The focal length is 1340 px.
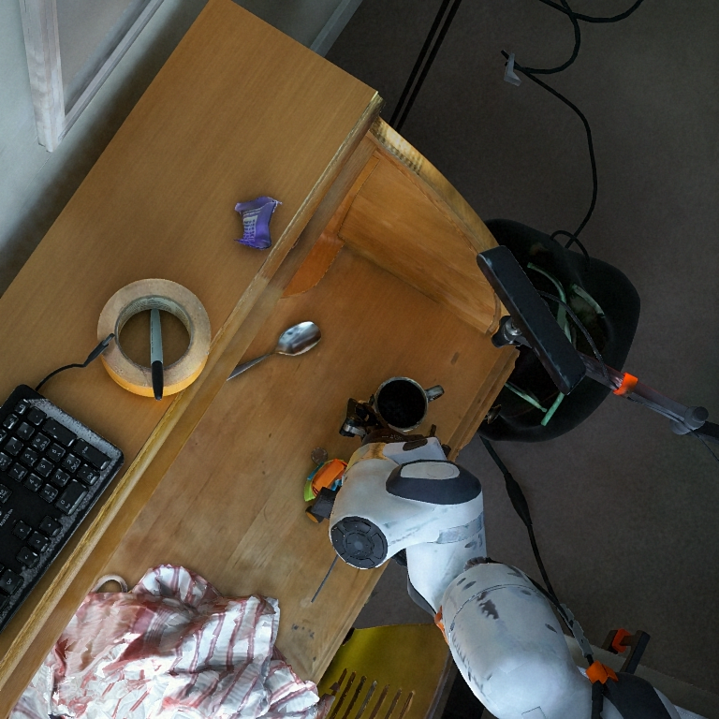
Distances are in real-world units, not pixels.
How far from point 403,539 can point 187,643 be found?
1.253 ft

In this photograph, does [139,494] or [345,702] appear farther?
[345,702]

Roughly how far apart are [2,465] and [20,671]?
0.723 feet

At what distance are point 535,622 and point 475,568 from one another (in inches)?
4.29

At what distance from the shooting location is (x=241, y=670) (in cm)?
175.1

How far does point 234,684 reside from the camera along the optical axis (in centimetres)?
173.4

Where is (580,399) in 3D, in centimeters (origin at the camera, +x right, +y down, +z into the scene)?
(39.3, 7.1, 238.0)

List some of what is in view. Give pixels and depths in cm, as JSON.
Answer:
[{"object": "purple packaging", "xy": [258, 215], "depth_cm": 145.9}, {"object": "marker", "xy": [157, 347], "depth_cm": 139.3}, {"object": "tape roll", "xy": [180, 374], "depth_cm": 139.0}, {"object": "metal spoon", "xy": [286, 344], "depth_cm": 189.4}]

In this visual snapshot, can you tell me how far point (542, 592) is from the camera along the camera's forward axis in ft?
4.35

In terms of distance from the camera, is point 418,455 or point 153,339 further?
point 418,455

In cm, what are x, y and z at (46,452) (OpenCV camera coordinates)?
(-32.2, 9.6, 137.6)

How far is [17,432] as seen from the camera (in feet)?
4.50

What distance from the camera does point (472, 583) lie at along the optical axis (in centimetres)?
133.6

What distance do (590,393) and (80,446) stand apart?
1228 mm

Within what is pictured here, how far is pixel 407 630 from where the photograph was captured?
1.93 meters

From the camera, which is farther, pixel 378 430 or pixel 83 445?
pixel 378 430

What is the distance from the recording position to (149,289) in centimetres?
140.4

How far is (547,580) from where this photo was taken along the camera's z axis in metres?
2.61
